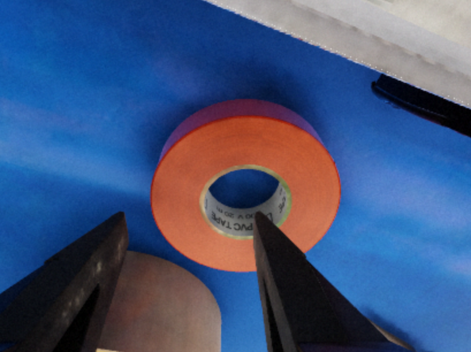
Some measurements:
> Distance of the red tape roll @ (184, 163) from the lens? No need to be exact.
Looks like 12cm.
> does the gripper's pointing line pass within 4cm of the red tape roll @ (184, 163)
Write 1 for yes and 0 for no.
1
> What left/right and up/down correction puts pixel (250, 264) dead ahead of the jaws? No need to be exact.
Adjust 2cm right and 3cm down.
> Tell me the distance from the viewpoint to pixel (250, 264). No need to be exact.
14cm.
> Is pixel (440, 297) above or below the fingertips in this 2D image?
Pixel (440, 297) appears below the fingertips in the 2D image.
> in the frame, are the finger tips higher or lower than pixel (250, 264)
In the frame, the finger tips appear higher than pixel (250, 264).
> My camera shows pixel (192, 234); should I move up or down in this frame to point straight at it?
Direction: down.
